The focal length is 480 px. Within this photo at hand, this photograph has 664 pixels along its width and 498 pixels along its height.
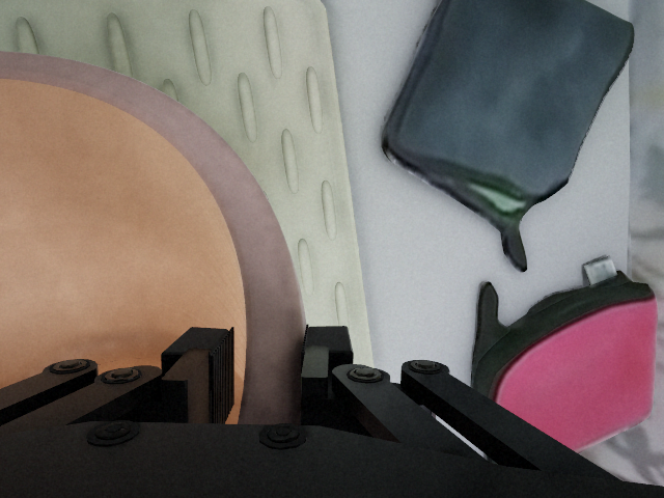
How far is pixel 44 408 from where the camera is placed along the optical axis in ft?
0.20

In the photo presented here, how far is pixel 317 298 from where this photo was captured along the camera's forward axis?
307 millimetres

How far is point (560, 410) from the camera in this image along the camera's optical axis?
1.201ft

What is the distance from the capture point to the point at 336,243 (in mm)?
304

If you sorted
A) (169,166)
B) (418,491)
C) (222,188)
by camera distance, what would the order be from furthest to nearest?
(169,166) > (222,188) > (418,491)

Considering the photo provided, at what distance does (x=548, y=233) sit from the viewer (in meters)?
0.37

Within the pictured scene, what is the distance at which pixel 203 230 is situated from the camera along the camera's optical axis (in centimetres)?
14.2

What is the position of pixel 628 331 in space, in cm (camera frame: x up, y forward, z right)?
(-6.2, 36.1, 22.4)

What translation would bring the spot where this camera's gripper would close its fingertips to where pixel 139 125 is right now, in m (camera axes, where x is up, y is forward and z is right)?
(0.056, 0.023, -0.038)

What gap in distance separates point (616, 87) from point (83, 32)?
14.29 inches

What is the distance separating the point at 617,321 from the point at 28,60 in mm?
384

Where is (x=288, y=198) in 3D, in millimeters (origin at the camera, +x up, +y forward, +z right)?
(30, 288, -26)

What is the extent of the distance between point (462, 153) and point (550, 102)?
70 mm

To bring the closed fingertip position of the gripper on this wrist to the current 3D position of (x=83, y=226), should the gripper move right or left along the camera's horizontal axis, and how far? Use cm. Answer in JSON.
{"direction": "left", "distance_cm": 8.3}

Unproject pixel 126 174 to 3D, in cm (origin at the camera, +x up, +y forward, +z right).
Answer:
(2.4, 15.3, -6.6)

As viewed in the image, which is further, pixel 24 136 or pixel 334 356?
pixel 24 136

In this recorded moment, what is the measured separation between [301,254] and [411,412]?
239 mm

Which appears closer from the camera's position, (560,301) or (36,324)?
(36,324)

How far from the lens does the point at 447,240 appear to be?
0.34 meters

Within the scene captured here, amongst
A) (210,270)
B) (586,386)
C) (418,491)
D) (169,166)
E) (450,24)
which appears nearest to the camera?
(418,491)

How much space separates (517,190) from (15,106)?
0.29 metres

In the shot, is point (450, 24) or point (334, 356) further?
point (450, 24)

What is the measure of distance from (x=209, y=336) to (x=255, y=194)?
3.4cm

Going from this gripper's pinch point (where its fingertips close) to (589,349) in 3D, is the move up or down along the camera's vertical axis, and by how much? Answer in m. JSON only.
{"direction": "down", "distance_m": 0.051}

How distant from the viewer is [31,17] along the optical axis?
0.23 m

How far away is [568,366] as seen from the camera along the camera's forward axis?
35.3cm

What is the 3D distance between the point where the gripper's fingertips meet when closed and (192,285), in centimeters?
10.0
